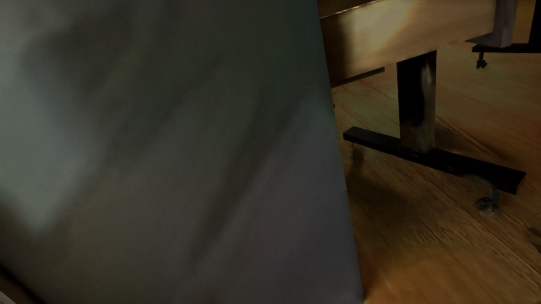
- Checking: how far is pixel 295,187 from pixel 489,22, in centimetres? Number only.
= 44.0
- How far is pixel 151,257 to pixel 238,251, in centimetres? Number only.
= 16.6
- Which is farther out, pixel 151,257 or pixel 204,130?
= pixel 151,257
